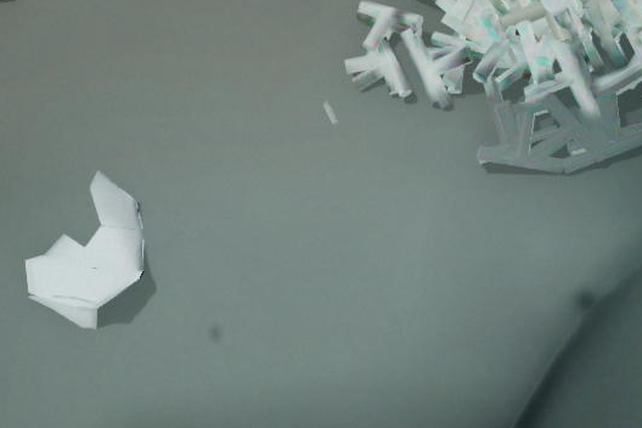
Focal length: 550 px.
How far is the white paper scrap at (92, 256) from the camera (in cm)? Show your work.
Real size: about 3.5 cm
Endpoints: (51, 308), (136, 203)
Size in pixels = sqrt((136 - 51)^2 + (308 - 203)^2) = 135 px
Depth = focal length * real size / size in pixels = 550 * 3.5 / 135 = 14.3 cm
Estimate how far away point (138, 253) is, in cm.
14.8
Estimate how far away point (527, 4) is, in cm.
12.4
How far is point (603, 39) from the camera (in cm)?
11.7
